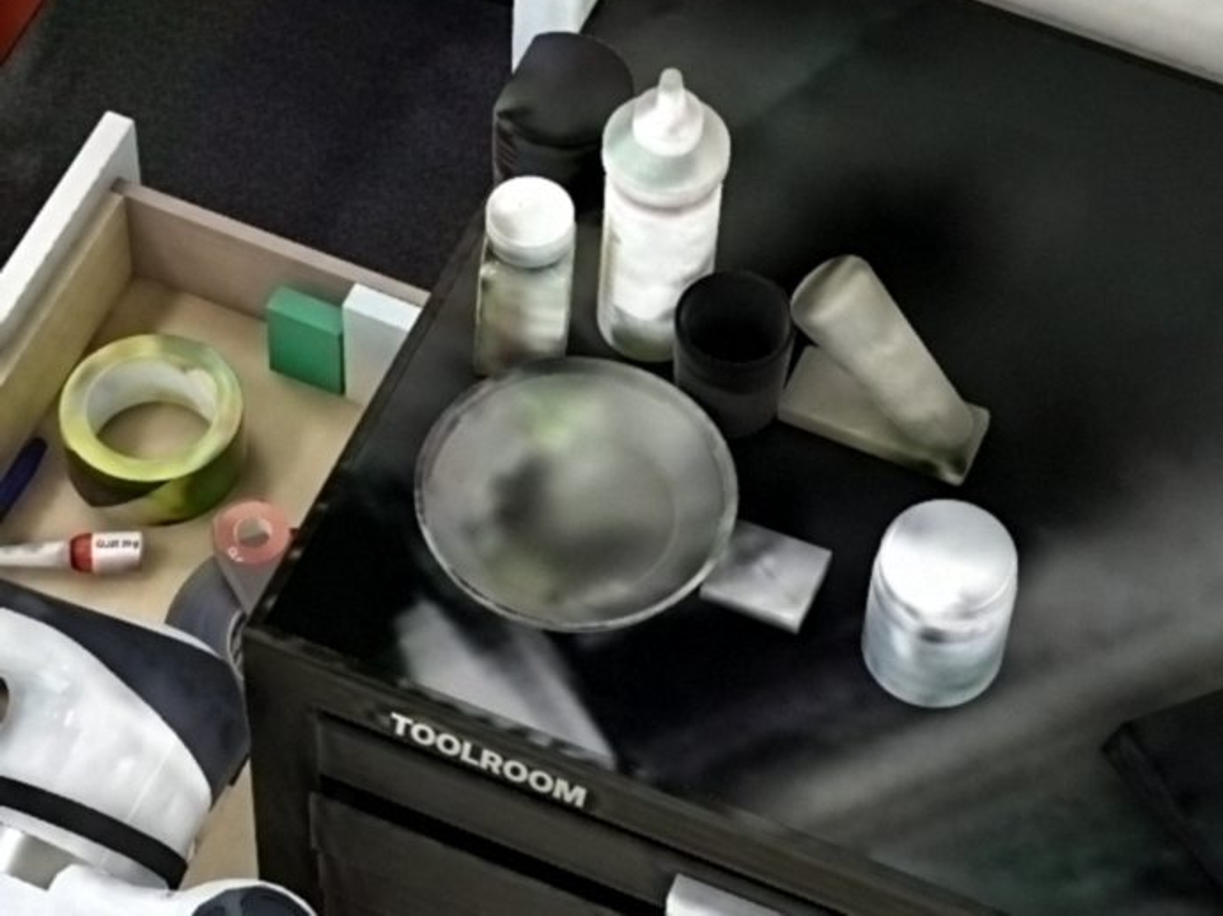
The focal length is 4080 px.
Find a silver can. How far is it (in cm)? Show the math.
Position in the image: (922, 557)
Edges: (919, 704), (960, 501)
Size in pixels = √((960 - 919)² + (704 - 501)²) = 207 px
Real size ≈ 9.3 cm
Distance = focal length · real size / size in pixels = 4080 · 9.3 / 207 = 183.3 cm
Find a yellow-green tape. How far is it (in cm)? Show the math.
Position in the image: (124, 502)
Edges: (143, 335), (164, 526)
Size in pixels = √((164 - 143)² + (526 - 335)²) = 192 px
Real size ≈ 11.9 cm
Distance = focal length · real size / size in pixels = 4080 · 11.9 / 192 = 252.9 cm
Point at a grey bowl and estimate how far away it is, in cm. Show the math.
Position in the image: (591, 495)
Edges: (414, 494), (736, 494)
Size in pixels = 736 - 414 = 322 px
Real size ≈ 14.1 cm
Distance = focal length · real size / size in pixels = 4080 · 14.1 / 322 = 178.7 cm
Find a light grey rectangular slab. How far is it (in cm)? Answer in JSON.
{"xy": [764, 566], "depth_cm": 178.5}
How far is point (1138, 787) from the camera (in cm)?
173.3
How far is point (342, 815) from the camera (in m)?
1.827
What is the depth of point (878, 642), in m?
1.742
